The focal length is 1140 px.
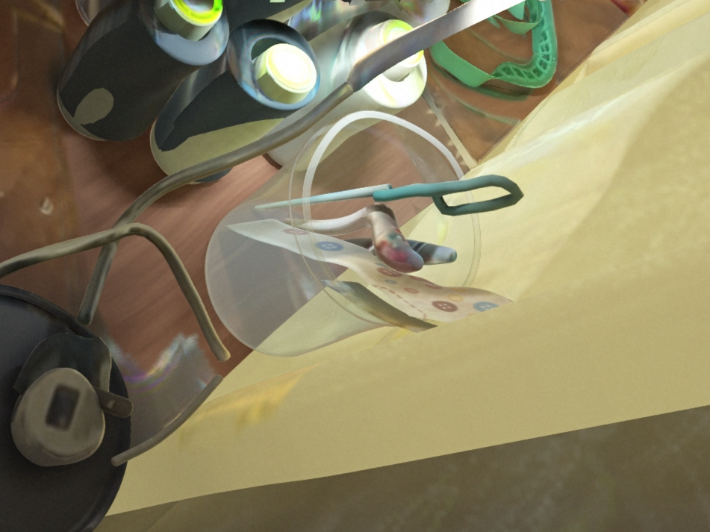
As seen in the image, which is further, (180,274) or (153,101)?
(153,101)

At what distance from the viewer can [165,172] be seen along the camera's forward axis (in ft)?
2.055

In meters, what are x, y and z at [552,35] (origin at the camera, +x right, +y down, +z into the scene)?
(0.141, -0.166, 0.817)

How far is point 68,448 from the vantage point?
1.571 ft

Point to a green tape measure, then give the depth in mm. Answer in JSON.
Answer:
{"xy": [529, 71], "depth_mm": 796}

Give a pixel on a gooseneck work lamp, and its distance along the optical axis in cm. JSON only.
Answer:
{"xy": [458, 17], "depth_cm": 50.1}

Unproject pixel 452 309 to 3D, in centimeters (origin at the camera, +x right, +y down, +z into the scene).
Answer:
(4.6, 2.0, 53.5)

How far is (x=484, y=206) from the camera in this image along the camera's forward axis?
581 millimetres

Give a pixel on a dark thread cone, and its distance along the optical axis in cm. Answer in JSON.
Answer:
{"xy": [180, 7], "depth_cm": 51.7}

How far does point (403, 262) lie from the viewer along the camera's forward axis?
0.590 m

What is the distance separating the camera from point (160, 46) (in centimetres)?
52.4

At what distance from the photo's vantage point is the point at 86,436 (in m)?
0.484

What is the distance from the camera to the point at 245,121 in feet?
1.868

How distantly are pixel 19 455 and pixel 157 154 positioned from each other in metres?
0.197

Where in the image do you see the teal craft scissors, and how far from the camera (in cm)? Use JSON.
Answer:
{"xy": [415, 189], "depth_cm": 59.1}

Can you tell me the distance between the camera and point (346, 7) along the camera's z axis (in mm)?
647

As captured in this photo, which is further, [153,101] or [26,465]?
[153,101]

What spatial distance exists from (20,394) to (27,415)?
1.8 cm

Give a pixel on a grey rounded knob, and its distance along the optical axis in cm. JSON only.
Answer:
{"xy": [57, 433], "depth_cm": 47.6}

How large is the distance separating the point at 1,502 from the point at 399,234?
0.787ft

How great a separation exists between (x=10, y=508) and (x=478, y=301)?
0.232 meters

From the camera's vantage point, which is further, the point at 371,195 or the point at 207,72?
the point at 371,195
